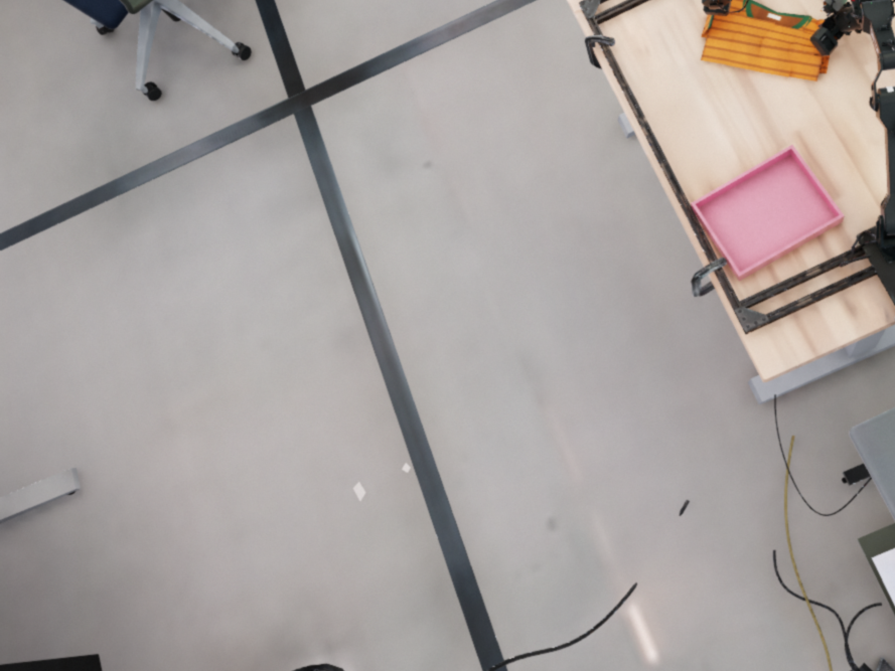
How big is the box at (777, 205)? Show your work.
Actual span ≈ 28.7 cm
Endpoints: (713, 243), (819, 182)
Apparent span = √((819 - 713)² + (243 - 182)²) = 122 px
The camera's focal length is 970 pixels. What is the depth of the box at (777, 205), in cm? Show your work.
Distance = focal length × actual span / apparent span = 970 × 28.7 / 122 = 228.2 cm
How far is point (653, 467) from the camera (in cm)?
301.2
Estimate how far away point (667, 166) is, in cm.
240.4
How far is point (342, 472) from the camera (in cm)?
322.6
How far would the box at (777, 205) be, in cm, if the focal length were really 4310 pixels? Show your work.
Distance = focal length × actual span / apparent span = 4310 × 28.7 / 122 = 1013.9 cm
